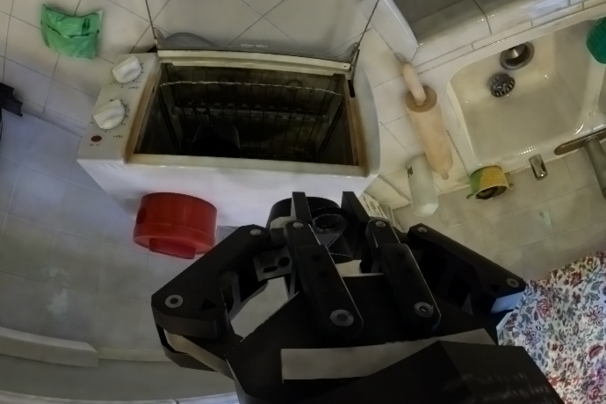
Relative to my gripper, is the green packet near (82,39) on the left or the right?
It's left for the green packet near (82,39).
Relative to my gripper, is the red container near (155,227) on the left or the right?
It's left for the red container near (155,227).
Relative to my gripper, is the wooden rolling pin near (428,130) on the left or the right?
It's right for the wooden rolling pin near (428,130).
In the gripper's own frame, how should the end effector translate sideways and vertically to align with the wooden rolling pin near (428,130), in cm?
It's 25.1 cm right and 1.7 cm down in the gripper's frame.
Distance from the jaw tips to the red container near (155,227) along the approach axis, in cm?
Roughly 15.9 cm ahead of the tips.
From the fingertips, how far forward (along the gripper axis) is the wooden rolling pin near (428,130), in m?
0.328 m.
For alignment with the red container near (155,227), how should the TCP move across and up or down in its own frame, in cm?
The alignment correction needed for the red container near (155,227) in the end effector's frame is 17.8 cm left and 10.6 cm down.
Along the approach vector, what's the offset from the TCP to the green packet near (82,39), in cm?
Something like 24.7 cm.
